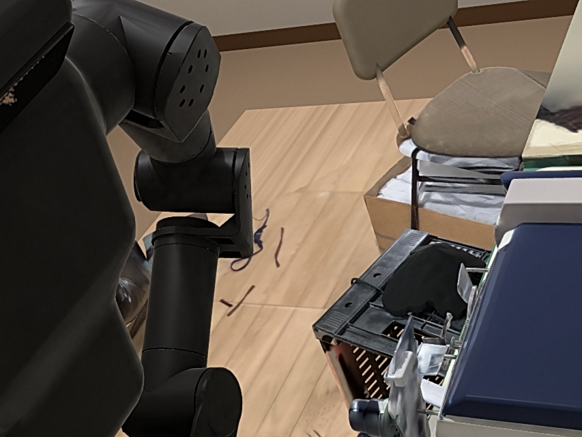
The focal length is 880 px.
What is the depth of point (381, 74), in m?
2.154
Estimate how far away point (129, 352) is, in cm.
71.7
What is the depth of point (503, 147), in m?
2.016
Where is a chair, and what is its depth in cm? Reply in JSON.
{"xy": [488, 141], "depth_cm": 205.9}
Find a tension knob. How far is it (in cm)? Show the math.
Location: (379, 418)
Endpoints: (348, 417), (399, 417)
Size in pixels = 399 - 348 = 51 px
True size: about 4.0 cm
Depth = focal length * true size / size in pixels = 880 * 4.0 / 51 = 69.0 cm
